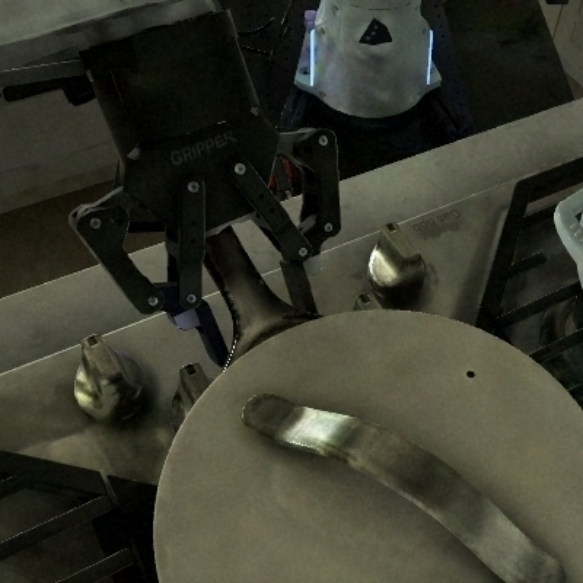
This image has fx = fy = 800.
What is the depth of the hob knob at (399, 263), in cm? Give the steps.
True size: about 5.1 cm
Edge pixels: (387, 300), (408, 239)
Size in pixels = sqrt((408 - 387)^2 + (300 - 239)^2) = 65 px
Depth = focal length * true size / size in pixels = 800 * 5.1 / 65 = 62.8 cm
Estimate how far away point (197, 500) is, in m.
0.336
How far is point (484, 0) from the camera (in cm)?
123.9
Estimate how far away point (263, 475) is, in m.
0.345
